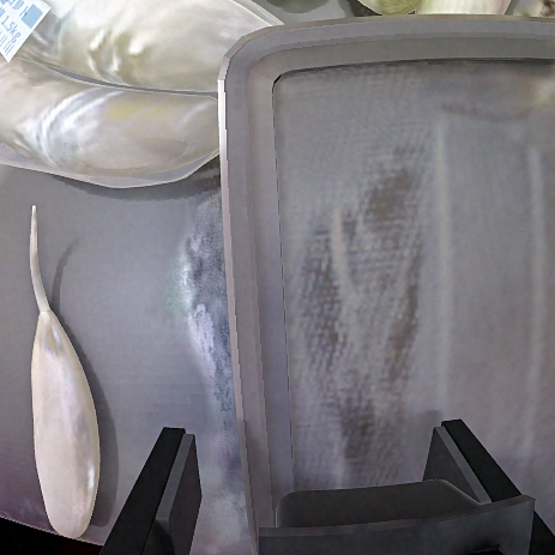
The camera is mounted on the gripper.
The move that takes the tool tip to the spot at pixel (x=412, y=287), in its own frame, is 4.2 centimeters right, 4.3 centimeters up and 5.2 centimeters forward.
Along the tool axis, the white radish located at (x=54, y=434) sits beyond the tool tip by 11.2 centimeters.
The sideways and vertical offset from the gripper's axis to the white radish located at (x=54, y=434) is 16.4 centimeters left and 8.3 centimeters down.
